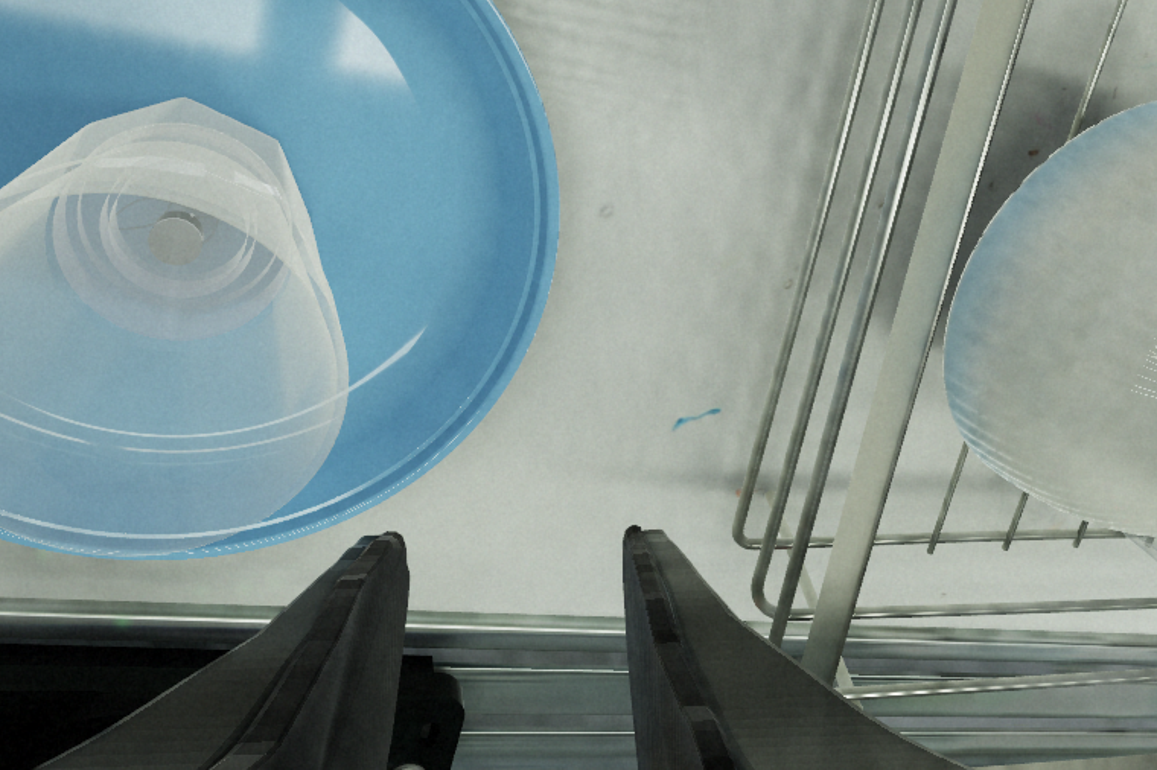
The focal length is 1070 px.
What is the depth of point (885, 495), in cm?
22.6
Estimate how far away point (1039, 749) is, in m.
0.454
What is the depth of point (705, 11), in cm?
28.8
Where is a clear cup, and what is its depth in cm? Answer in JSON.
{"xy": [145, 335], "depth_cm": 26.7}
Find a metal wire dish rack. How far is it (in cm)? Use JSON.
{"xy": [978, 92], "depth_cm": 19.6}
